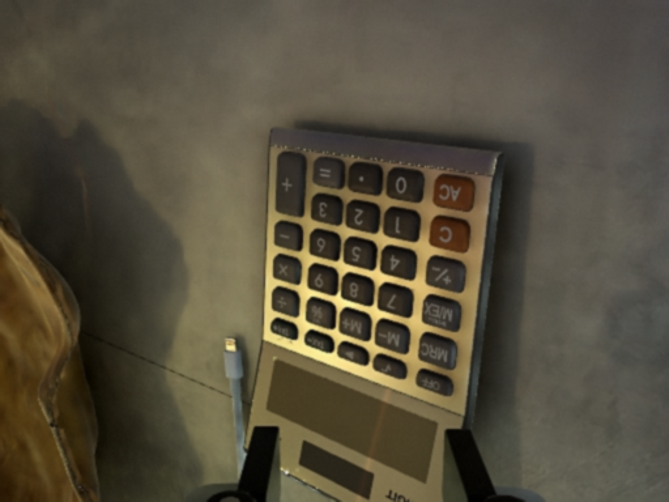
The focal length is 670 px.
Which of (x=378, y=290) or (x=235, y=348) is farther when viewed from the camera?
(x=235, y=348)

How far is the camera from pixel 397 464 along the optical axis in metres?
0.25

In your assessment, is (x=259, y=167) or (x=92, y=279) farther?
(x=92, y=279)

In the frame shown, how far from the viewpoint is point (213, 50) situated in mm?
294

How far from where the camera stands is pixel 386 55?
0.24m

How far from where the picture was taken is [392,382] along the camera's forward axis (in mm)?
248

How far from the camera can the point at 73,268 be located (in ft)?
1.33

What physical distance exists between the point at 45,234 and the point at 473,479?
0.34 metres

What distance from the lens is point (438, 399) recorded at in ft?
0.78

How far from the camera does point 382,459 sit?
0.820ft

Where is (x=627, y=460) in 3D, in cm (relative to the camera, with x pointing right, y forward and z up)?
(9.3, 21.3, -6.7)

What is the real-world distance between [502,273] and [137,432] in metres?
0.26

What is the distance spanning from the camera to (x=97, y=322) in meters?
0.40

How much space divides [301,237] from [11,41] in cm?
25.6

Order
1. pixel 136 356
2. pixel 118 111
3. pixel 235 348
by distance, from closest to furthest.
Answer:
pixel 235 348 → pixel 118 111 → pixel 136 356

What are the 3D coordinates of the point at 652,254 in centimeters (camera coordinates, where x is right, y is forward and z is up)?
(9.3, 19.6, -0.1)
